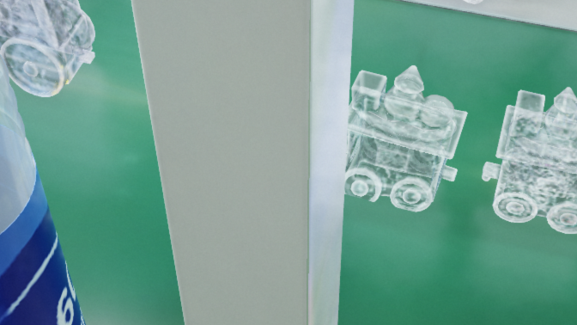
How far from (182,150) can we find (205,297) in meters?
0.062

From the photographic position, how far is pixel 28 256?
283 millimetres

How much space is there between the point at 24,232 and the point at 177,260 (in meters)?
0.053

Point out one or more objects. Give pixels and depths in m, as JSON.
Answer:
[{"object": "clear toy car", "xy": [565, 152], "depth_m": 0.424}, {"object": "toy train wagon", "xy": [381, 158], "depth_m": 0.453}]

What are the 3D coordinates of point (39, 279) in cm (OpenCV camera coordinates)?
(-8.1, 3.8, 29.3)

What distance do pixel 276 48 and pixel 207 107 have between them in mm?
28

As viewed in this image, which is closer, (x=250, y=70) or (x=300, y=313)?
(x=250, y=70)

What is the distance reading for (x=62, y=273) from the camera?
31.2 cm

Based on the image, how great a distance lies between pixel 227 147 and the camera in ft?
0.712

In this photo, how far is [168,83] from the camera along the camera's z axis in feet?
0.681

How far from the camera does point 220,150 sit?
0.219 meters

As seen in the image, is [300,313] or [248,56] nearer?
[248,56]

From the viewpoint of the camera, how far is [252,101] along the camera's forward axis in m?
0.203

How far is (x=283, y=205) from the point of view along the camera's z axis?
0.741 feet

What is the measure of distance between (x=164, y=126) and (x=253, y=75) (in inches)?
1.29

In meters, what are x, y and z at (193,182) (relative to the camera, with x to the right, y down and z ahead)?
(-0.024, 0.005, 0.230)

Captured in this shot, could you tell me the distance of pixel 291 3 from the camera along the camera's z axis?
18.0cm

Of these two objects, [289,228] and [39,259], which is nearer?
[289,228]
